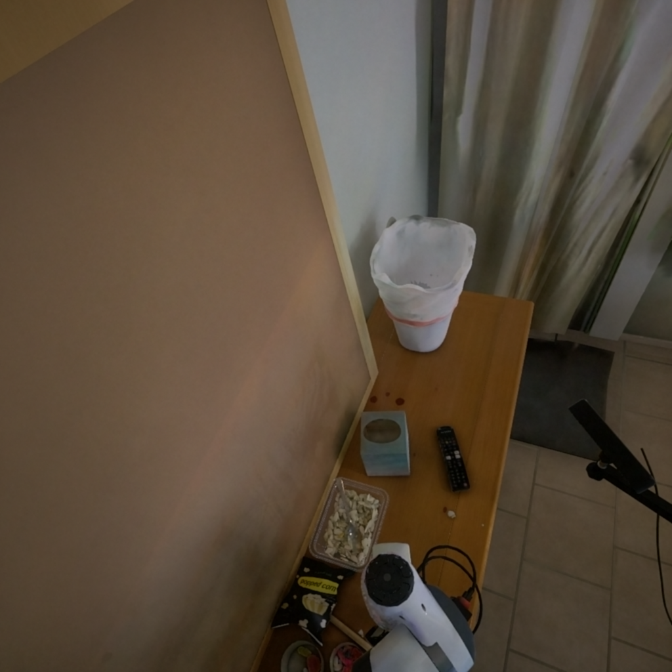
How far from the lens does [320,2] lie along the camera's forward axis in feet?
2.77

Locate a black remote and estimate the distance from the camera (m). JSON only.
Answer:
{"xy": [447, 445], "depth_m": 1.187}

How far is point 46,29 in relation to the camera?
0.39 meters

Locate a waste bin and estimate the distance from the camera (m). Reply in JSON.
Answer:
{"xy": [419, 281], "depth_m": 1.453}

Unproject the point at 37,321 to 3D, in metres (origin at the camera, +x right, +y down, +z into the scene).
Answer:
(-0.270, -0.013, 0.422)

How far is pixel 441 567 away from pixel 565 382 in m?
1.51

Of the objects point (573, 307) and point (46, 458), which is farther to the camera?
point (573, 307)

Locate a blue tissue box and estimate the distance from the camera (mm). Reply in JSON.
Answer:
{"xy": [382, 445], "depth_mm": 1102}

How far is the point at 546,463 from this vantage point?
2.01m

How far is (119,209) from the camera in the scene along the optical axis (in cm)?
48.0

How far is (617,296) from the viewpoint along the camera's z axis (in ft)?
7.03

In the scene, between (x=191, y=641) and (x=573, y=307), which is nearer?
(x=191, y=641)

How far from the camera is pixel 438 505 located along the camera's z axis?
1.12 meters

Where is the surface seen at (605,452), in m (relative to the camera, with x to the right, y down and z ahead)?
(0.458, 0.198, 0.793)

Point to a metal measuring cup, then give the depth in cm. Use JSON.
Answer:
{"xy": [293, 663], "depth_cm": 96.5}

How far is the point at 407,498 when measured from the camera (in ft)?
3.75

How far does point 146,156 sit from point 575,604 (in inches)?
77.75

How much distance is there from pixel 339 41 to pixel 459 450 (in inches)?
37.95

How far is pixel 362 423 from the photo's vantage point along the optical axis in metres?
1.15

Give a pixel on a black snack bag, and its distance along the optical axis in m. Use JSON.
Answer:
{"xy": [308, 604], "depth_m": 0.979}

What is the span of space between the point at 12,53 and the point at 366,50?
910mm

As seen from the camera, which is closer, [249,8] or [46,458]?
[46,458]
